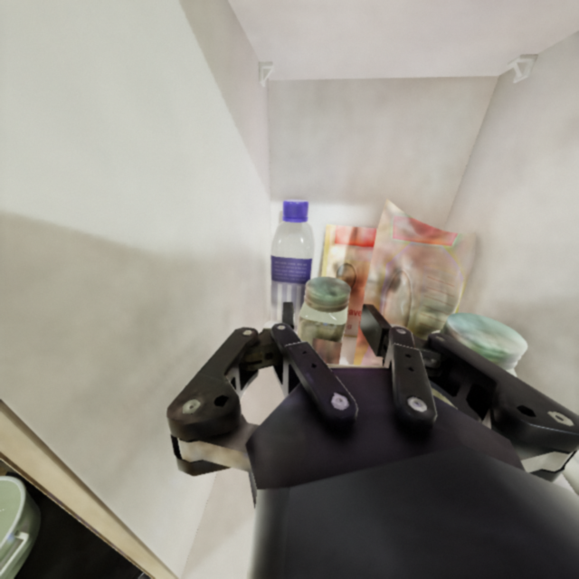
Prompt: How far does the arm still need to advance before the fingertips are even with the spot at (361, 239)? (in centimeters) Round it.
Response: 13 centimeters

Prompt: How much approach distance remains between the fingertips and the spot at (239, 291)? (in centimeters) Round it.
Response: 2 centimeters

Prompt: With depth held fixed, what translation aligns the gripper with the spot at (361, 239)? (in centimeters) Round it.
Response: 6 centimeters right and 4 centimeters up

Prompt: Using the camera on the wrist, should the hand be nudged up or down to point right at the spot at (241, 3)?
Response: up

